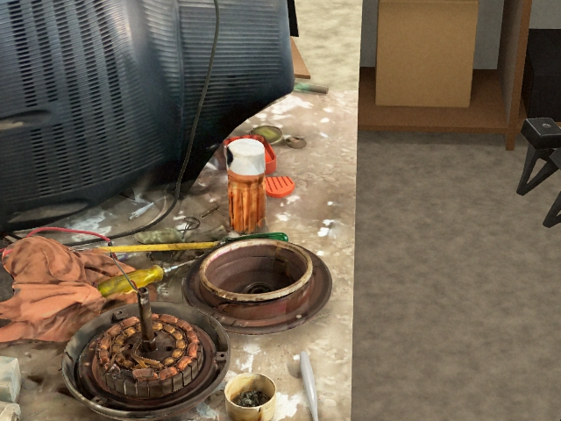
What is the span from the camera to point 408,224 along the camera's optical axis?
2888mm

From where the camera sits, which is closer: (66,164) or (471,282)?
(66,164)

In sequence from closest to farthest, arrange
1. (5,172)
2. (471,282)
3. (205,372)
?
1. (205,372)
2. (5,172)
3. (471,282)

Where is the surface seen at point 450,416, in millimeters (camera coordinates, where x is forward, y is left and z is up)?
(2280, -370, -448)

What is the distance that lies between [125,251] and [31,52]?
0.297 m

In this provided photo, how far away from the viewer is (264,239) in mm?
1425

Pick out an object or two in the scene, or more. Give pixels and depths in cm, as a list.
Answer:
- cream tub [230, 395]: 123.5 cm
- brown motor housing [221, 288]: 141.2 cm
- copper wound stator [135, 355]: 120.5 cm
- orange ribbed cover [274, 190]: 160.6 cm

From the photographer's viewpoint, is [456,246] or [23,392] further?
[456,246]

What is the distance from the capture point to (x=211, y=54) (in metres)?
1.432

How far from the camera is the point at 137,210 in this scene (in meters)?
1.584

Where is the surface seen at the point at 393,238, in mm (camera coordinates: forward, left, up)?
(2837, -306, -75)

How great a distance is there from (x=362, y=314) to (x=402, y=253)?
0.281 meters

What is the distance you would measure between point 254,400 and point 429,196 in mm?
1854

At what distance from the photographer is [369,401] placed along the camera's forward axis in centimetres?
232.2

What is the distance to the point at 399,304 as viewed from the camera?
8.532 feet

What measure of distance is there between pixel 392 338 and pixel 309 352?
1.211m

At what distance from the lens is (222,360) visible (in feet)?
4.044

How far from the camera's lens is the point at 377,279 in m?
2.688
